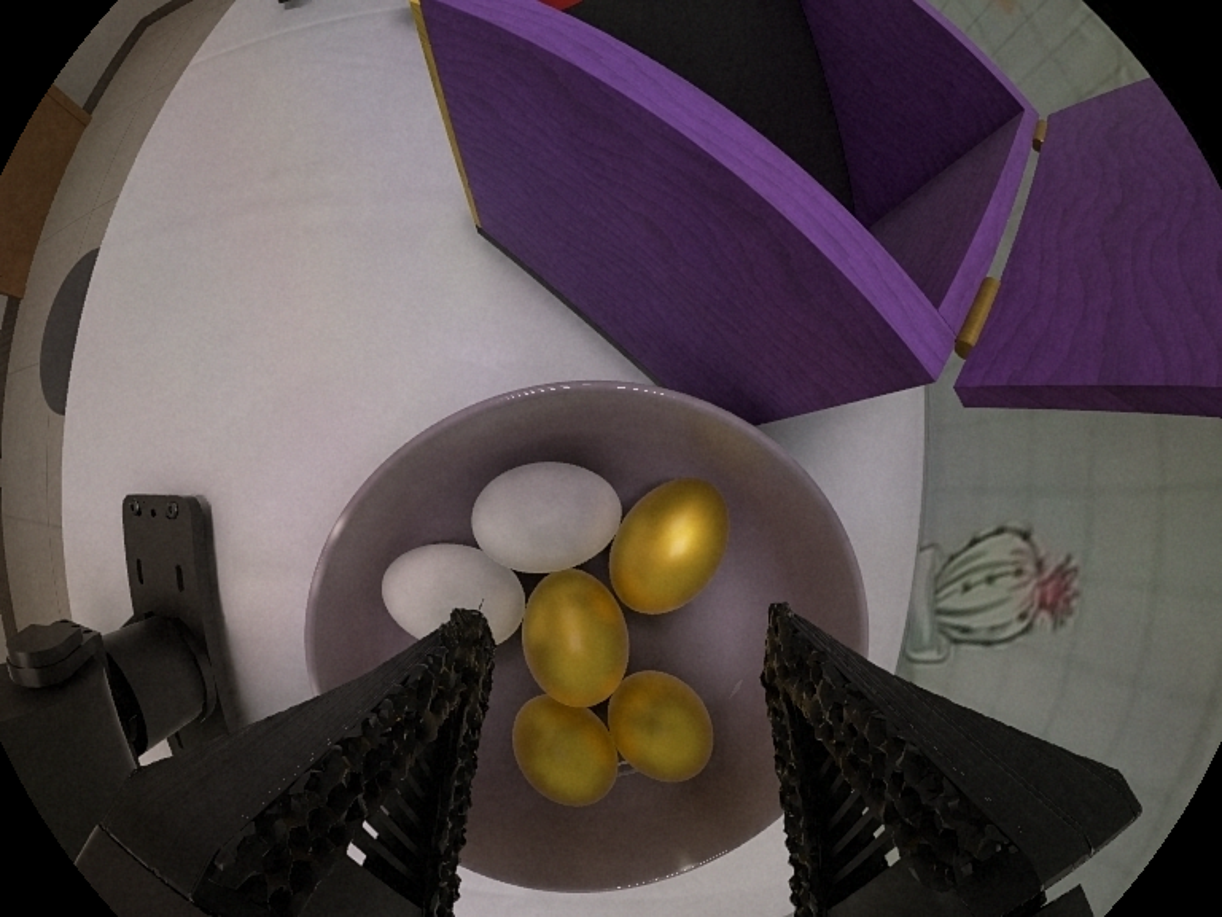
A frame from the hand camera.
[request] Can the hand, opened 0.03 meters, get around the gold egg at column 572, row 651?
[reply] no
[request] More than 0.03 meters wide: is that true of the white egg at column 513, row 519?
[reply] yes
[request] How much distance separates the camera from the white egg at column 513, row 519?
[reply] The z-distance from the camera to the white egg at column 513, row 519 is 0.161 meters.
